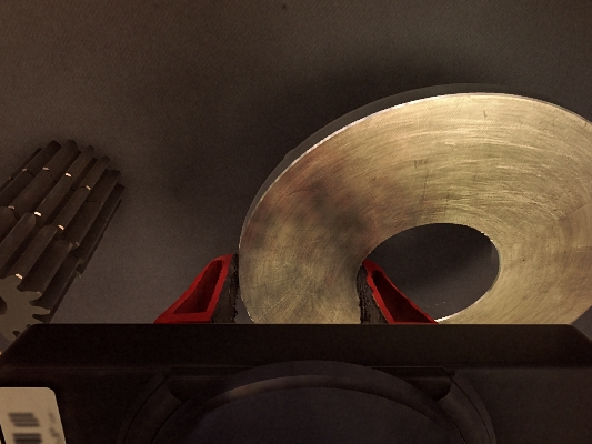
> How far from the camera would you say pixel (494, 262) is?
It's about 16 centimetres away.
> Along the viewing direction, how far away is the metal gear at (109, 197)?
The depth is 19 centimetres.
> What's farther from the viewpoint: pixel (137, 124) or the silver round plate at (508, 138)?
pixel (137, 124)
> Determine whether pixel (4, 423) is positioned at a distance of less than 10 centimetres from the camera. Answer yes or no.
Yes.
